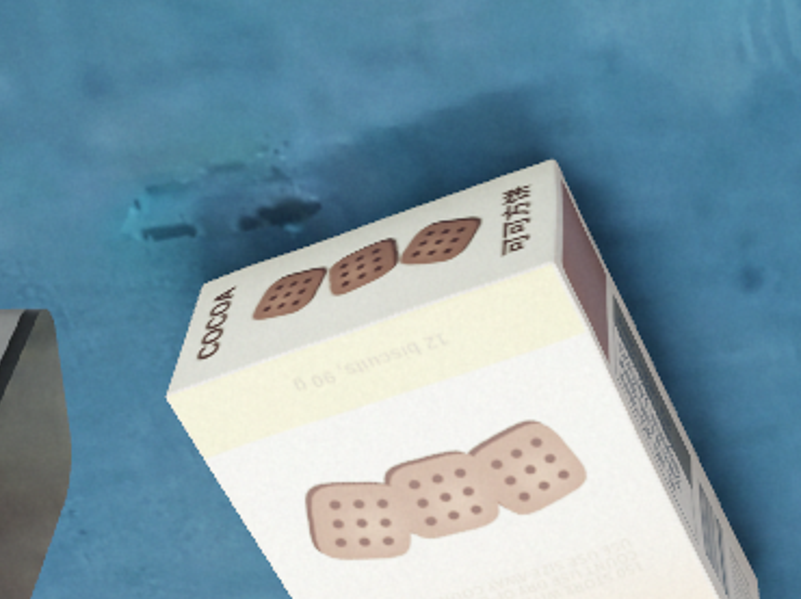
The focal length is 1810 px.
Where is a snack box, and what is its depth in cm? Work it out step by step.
Position in the image: (386, 472)
Endpoints: (289, 592), (673, 408)
Span in the image = sqrt((673 - 289)^2 + (592 - 408)^2) = 426 px
Real span: about 10.8 cm
Depth = focal length * real span / span in the image = 1810 * 10.8 / 426 = 45.9 cm
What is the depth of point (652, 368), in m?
0.476
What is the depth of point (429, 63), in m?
0.440
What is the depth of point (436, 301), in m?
0.413
